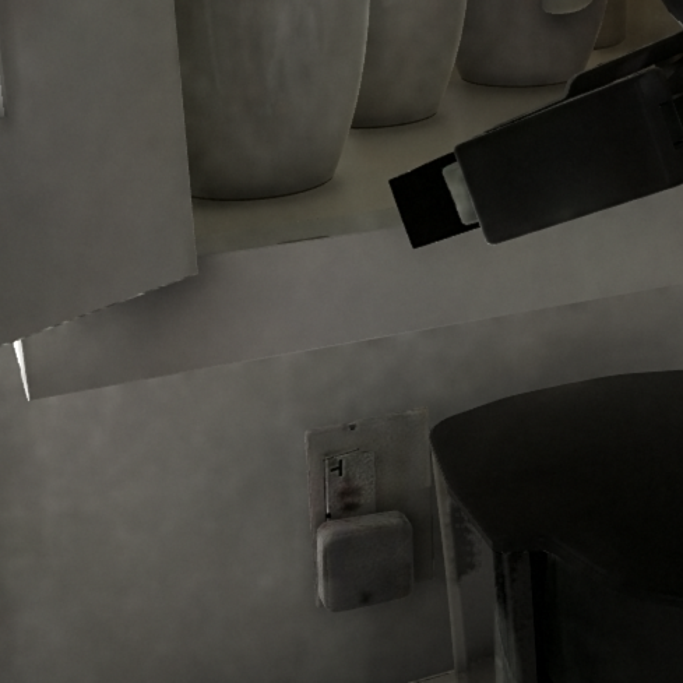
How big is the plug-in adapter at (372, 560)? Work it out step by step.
Real span ~ 5.8 cm
Edges: (318, 569), (413, 554)
Span in the image = sqrt((413 - 318)**2 + (569 - 554)**2) = 96 px
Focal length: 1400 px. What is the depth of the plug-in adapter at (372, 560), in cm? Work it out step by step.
Distance from the camera = focal length * real span / span in the image = 1400 * 5.8 / 96 = 84.6 cm
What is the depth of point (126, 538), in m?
0.809
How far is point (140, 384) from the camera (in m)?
0.785
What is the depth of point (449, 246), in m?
0.465
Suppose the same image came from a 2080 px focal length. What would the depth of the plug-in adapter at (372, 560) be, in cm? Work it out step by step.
Distance from the camera = focal length * real span / span in the image = 2080 * 5.8 / 96 = 125.7 cm
